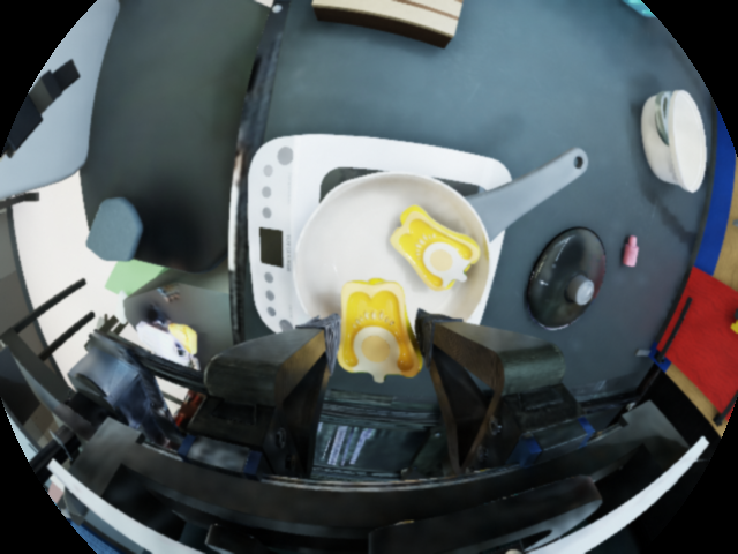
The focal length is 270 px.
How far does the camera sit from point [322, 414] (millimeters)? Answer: Approximately 261 mm.
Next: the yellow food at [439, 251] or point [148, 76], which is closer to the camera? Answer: The yellow food at [439, 251] is the nearer one.
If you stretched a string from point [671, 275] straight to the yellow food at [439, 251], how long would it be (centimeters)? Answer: About 44.9 cm apart.
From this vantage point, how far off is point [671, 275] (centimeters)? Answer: 22.6 cm from the camera.
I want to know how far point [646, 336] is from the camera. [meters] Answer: Its depth is about 0.270 m.
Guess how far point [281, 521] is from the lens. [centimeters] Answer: Its depth is about 3.0 cm.
